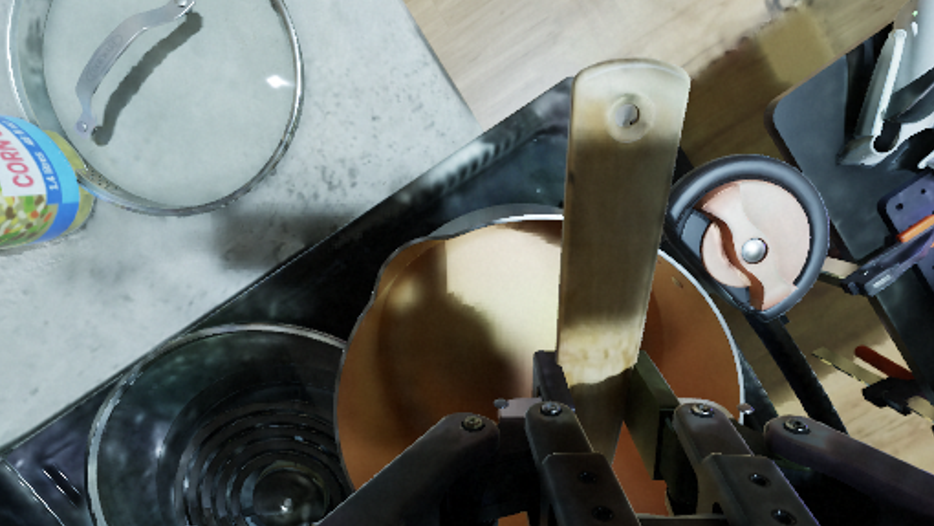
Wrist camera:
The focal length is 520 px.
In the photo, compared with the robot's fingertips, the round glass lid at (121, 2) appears higher.
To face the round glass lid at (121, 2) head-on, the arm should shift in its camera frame up.
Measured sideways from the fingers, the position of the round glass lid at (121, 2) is 29.5 centimeters to the left.
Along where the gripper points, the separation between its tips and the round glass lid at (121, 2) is 25.1 centimeters.
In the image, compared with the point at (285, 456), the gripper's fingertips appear higher.
